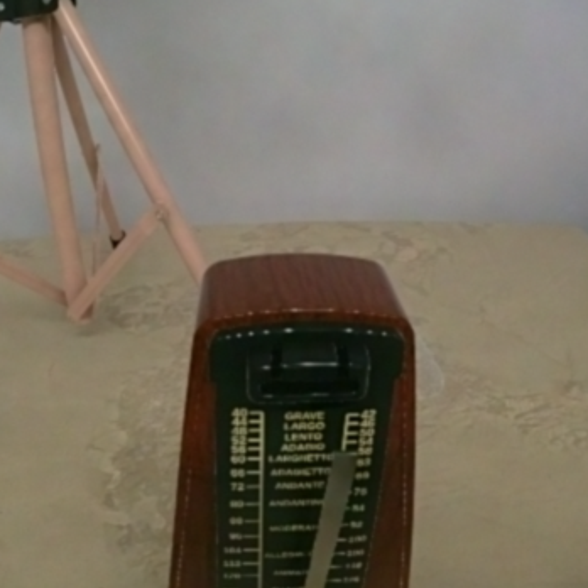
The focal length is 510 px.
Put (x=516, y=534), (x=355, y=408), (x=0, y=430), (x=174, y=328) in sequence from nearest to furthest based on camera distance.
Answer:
(x=355, y=408), (x=516, y=534), (x=0, y=430), (x=174, y=328)

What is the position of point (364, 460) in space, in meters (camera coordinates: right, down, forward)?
(0.014, 0.032, 0.094)

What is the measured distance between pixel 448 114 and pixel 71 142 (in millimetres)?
457

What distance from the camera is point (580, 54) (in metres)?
0.567

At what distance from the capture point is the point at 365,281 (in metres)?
0.095

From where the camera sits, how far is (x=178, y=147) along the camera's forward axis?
0.566 m

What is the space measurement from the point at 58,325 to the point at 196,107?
0.952ft

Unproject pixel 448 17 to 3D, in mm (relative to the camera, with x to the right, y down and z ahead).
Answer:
(189, -329, 528)

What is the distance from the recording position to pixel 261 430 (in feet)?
0.294

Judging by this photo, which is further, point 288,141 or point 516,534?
point 288,141

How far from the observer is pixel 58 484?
0.889 feet

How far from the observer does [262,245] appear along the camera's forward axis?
56.5 cm

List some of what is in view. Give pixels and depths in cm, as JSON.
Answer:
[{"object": "brown wooden metronome", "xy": [269, 551], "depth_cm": 10.3}]

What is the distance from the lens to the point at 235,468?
93 mm

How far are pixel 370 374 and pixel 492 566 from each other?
225 millimetres

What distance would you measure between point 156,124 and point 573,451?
523 millimetres

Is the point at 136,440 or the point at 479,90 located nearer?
the point at 136,440

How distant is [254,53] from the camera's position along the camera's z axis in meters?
0.523
